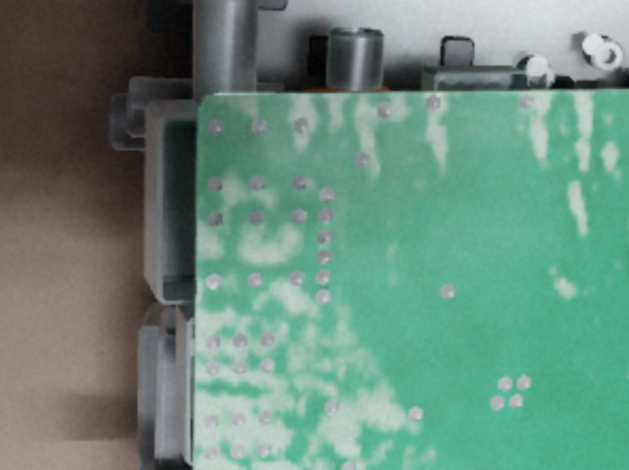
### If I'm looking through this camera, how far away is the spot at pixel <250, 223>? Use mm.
Depth: 206 mm.

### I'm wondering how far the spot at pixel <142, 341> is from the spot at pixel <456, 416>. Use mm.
approx 55 mm

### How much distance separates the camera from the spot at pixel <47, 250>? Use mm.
I'd say 255 mm.

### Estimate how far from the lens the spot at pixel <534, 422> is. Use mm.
Roughly 226 mm from the viewpoint.

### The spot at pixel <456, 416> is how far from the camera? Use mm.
Estimated at 223 mm.

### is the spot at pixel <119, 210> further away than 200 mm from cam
Yes.

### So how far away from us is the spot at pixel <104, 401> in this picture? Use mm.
Depth: 263 mm.

